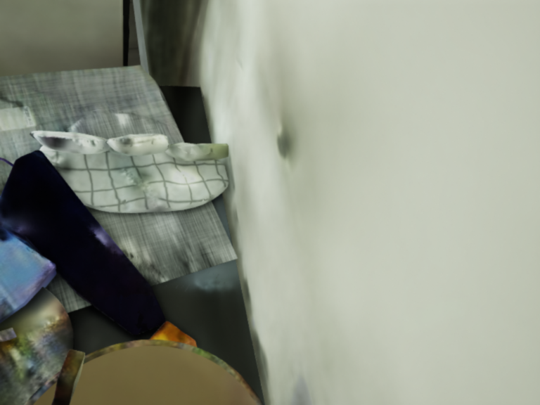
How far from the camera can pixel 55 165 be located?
773mm

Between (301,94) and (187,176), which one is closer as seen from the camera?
(301,94)

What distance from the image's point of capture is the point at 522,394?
28.0cm

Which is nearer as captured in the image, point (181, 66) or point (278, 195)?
point (278, 195)

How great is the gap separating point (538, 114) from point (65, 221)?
0.662 m

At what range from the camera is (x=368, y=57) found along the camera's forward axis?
41.6cm

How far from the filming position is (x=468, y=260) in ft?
1.033

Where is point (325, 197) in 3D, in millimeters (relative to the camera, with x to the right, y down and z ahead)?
(58, -6, 504)

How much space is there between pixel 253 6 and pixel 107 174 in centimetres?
35.7

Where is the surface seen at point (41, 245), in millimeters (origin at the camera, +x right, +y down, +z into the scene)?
(-336, 62, 699)

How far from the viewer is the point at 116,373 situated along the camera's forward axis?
21.23 inches

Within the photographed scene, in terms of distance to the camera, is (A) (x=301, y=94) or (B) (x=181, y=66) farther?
(B) (x=181, y=66)

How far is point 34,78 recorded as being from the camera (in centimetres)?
86.3

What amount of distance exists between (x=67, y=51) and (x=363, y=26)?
2.481 feet

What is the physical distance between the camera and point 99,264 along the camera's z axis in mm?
712

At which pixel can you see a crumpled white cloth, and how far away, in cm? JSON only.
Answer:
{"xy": [100, 171], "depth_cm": 79.0}

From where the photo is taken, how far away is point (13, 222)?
68.6 centimetres

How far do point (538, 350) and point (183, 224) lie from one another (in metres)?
0.609
